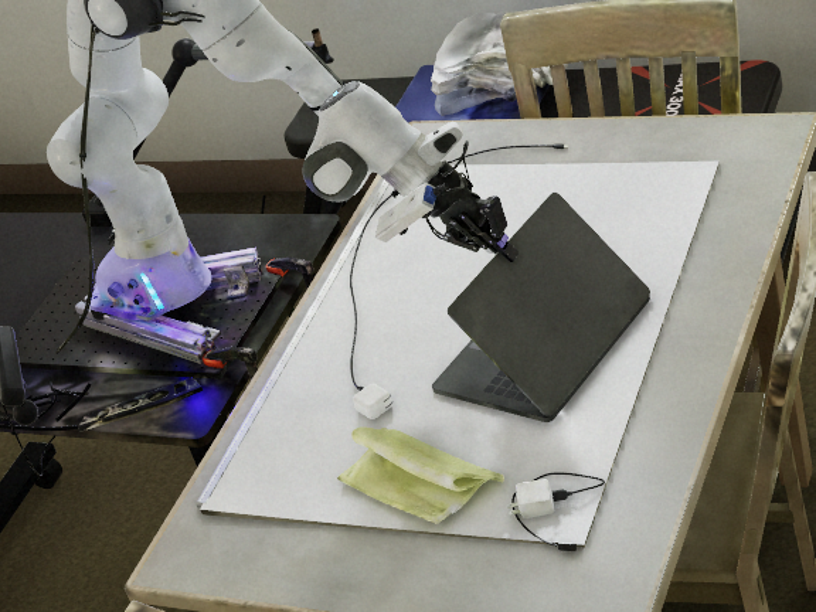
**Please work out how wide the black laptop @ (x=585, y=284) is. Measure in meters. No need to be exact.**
~0.2 m.

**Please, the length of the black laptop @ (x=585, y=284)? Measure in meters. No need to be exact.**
~0.3 m.

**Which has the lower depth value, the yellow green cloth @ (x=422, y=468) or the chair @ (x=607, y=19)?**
The yellow green cloth.

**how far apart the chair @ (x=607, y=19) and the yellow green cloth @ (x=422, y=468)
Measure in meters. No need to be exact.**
~1.1 m.

